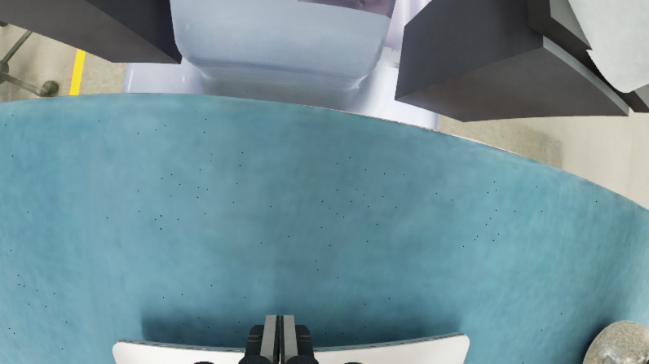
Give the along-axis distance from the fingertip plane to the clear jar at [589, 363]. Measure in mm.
9 millimeters
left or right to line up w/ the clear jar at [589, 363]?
right
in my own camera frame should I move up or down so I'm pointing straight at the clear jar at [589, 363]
down
